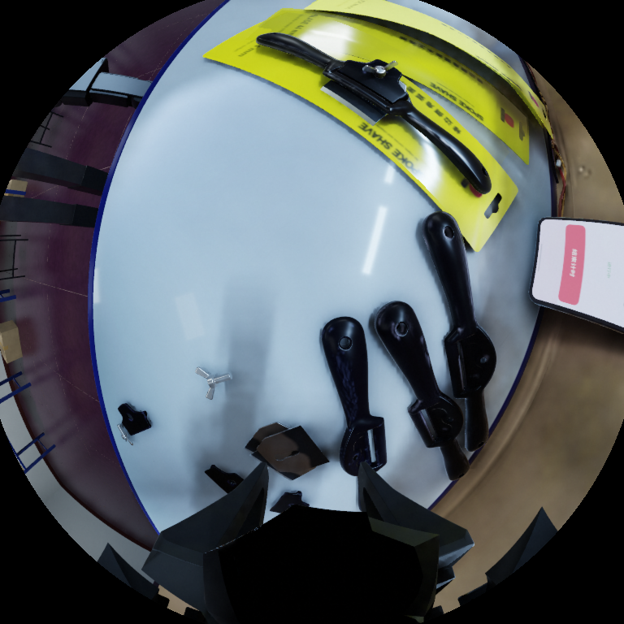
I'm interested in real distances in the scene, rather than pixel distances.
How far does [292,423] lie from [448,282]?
138 millimetres

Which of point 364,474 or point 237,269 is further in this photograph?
point 237,269

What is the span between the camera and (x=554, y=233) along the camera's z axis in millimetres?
97

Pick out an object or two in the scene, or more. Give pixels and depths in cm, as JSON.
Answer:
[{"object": "black spokeshave", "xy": [370, 86], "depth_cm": 8.7}, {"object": "silver wing screw", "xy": [210, 394], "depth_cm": 13.4}]

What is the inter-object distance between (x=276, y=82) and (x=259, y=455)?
10.76 inches

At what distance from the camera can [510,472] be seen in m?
0.11

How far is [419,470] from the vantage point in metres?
0.16

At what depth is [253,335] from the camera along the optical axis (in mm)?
134

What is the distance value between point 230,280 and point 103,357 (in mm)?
151

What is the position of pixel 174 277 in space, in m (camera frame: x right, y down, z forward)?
(-0.089, -0.022, 0.127)

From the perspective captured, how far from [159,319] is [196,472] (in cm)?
15.4

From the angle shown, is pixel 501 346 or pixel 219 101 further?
pixel 501 346

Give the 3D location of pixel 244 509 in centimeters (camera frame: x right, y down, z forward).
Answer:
(-2.6, 7.8, 6.3)

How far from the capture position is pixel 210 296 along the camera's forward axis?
130mm

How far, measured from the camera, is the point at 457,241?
107 mm

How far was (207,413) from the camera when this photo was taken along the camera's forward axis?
146 millimetres

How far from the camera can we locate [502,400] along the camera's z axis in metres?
0.14

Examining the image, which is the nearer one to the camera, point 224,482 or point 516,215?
point 516,215
